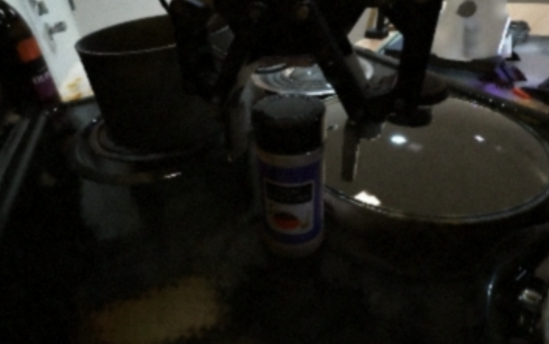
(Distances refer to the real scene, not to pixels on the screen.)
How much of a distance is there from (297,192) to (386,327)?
9.0cm

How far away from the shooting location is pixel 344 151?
18.7 centimetres

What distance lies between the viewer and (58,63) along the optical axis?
1094 millimetres

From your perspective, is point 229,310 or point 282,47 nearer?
point 282,47

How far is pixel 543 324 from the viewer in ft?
0.645

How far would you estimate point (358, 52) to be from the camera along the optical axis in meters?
0.578

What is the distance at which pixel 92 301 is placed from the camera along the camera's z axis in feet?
0.721

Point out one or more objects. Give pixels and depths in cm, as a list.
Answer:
- spice jar (290, 193): 20.7 cm
- stove burner coil (545, 310): 20.1 cm

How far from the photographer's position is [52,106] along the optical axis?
471 millimetres

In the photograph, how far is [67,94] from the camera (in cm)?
54.1

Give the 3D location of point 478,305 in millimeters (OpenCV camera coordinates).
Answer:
(113, 74, 211)

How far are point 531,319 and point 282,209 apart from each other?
149mm

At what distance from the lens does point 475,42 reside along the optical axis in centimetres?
75.5

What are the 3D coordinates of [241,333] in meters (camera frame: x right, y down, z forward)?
(-0.022, 0.094, 0.203)

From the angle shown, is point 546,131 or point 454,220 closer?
point 454,220

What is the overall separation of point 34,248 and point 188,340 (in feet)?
0.531

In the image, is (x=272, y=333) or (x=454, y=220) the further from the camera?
(x=454, y=220)

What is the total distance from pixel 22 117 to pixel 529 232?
588mm
